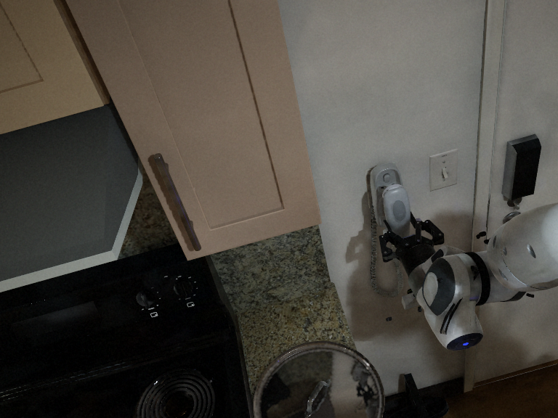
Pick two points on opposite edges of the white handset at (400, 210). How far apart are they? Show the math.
Real span ≈ 5.7 cm
Edges: (384, 212), (410, 209)
Span in pixels = √((410 − 384)² + (212 − 209)²) = 26 px
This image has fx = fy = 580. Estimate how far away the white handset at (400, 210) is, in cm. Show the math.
Distance = focal length × real span / span in pixels = 580 × 5.7 / 26 = 127.2 cm
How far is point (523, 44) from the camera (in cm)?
121.9
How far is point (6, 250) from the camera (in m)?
0.748
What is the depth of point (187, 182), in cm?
88.3
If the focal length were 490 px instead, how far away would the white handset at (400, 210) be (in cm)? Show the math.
Distance = focal length × real span / span in pixels = 490 × 5.7 / 26 = 107.4 cm
